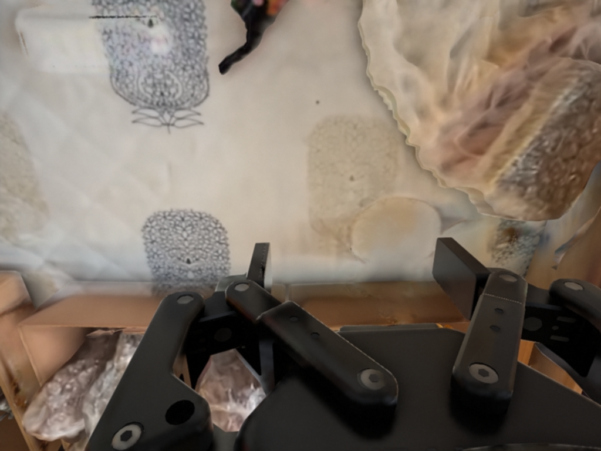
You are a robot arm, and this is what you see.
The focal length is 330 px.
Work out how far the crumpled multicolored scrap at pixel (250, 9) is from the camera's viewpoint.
About 9.0 in
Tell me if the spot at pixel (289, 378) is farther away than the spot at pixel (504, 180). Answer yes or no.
No
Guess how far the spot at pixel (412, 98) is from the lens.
About 10.4 in
